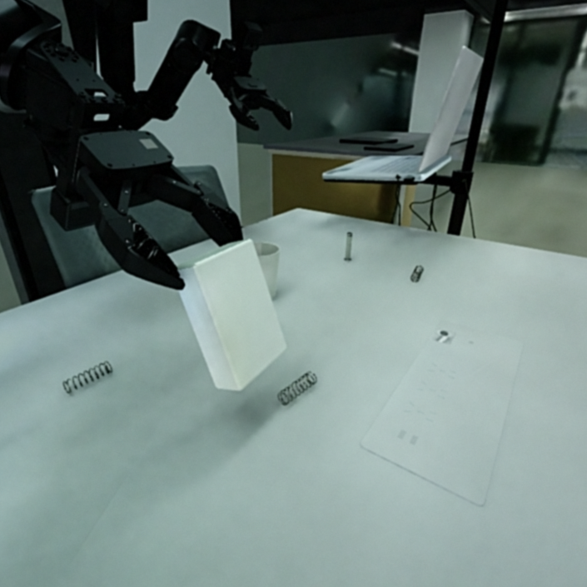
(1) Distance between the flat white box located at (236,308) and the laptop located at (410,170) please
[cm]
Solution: 72.6
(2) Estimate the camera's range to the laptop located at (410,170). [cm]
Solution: 91.5
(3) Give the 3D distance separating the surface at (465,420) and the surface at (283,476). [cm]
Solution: 19.6
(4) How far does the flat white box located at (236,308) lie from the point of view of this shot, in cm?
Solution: 34.8
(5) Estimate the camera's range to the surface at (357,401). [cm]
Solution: 41.7
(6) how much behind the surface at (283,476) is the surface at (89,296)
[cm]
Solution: 30.3
